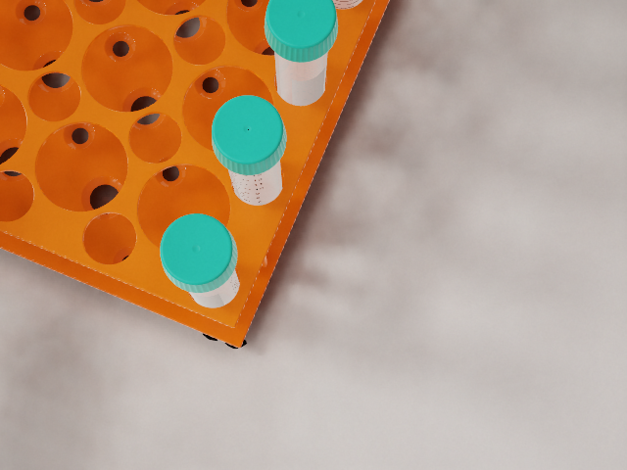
Q: At what distance from the camera does point x=418, y=269 appear?
Options: 267 millimeters | 470 millimeters
A: 470 millimeters
Q: How far would I have to move to get from point x=418, y=269 to point x=500, y=197 in a straight line?
Options: 24 millimeters | 41 millimeters | 15 millimeters
A: 41 millimeters
Q: Using depth, how far is point x=515, y=78 from point x=624, y=310?
Options: 95 millimeters | 162 millimeters
A: 95 millimeters
Q: Determine whether point x=500, y=197 is positioned at a distance of less than 230 millimeters from the camera.
Options: No | Yes
A: No
Q: ok so point x=21, y=160 and point x=590, y=57, which one is further away from the camera in this shot
Options: point x=21, y=160 | point x=590, y=57
A: point x=590, y=57
Q: From the camera's point of view, is point x=624, y=310 more than 300 millimeters away?
Options: No | Yes
A: Yes
Q: How far off is point x=515, y=78 from whoever took this picture?
Options: 484 millimeters | 104 millimeters | 224 millimeters
A: 484 millimeters
Q: Distance of point x=569, y=188 from the lens?
Options: 476 millimeters | 4887 millimeters | 2249 millimeters | 1035 millimeters
A: 476 millimeters
